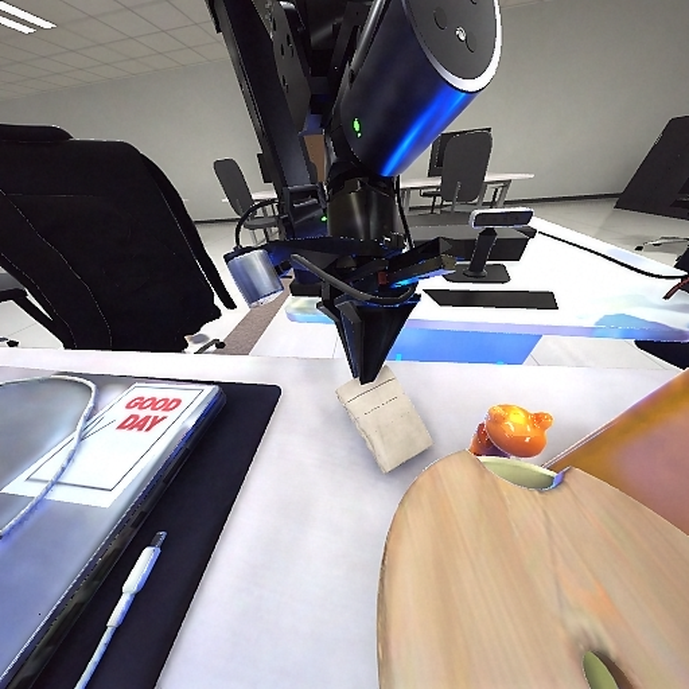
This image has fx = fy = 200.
From where the picture was taken, the black mat at column 168, row 584 is about 11.6 cm away.
The estimated depth of the surface at column 466, row 81 from the camera is 9.0 cm.
From the camera's viewpoint, the closer of the surface at column 688, row 552 and the laptop at column 50, row 561 is the surface at column 688, row 552.
